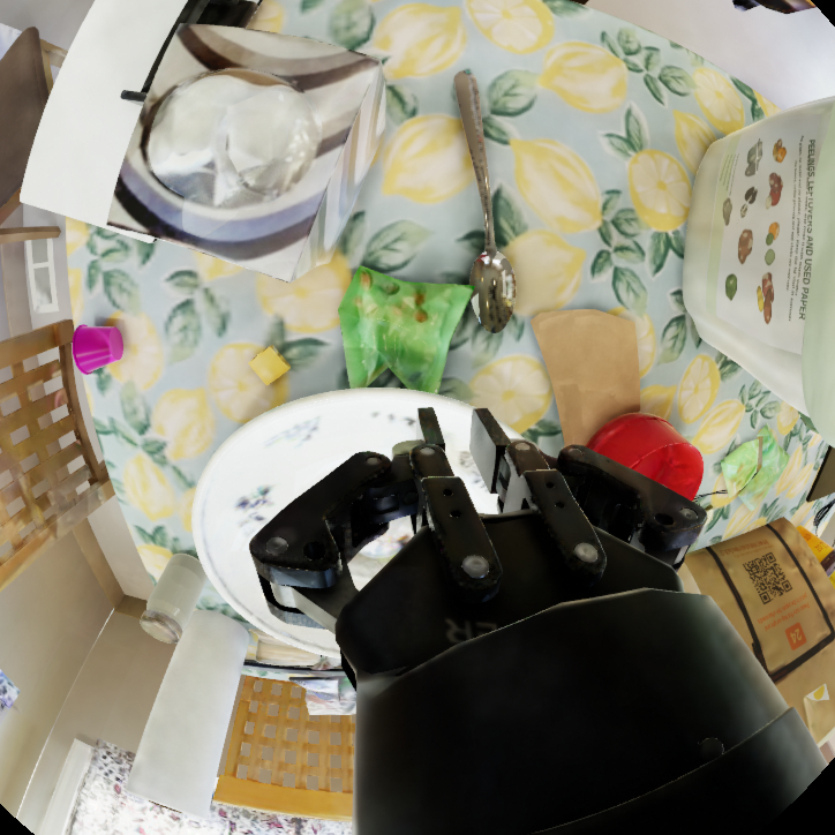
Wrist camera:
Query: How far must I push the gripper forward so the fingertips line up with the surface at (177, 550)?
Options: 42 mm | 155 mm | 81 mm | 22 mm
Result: 155 mm
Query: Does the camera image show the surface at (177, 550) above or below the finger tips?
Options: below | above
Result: below
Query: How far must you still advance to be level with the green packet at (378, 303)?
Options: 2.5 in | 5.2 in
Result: 5.2 in
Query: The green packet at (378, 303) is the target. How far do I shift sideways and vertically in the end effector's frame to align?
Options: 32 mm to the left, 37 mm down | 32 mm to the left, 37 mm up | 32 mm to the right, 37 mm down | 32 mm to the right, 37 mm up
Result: 32 mm to the left, 37 mm up
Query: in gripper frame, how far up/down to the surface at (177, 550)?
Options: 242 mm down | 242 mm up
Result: 242 mm down
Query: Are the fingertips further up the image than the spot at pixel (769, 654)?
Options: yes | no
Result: yes
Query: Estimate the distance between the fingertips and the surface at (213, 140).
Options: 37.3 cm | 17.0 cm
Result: 17.0 cm
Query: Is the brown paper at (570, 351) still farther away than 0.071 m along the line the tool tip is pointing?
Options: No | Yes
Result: Yes
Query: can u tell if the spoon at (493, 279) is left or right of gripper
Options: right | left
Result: right
